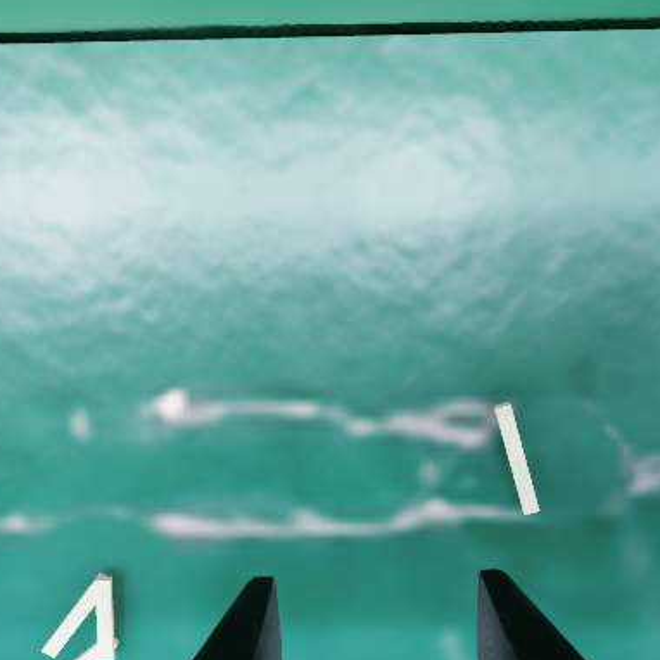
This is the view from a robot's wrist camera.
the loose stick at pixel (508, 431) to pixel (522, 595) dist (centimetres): 5
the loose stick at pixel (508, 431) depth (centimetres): 14
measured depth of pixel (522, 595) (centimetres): 9
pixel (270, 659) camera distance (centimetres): 10
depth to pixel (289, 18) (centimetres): 13
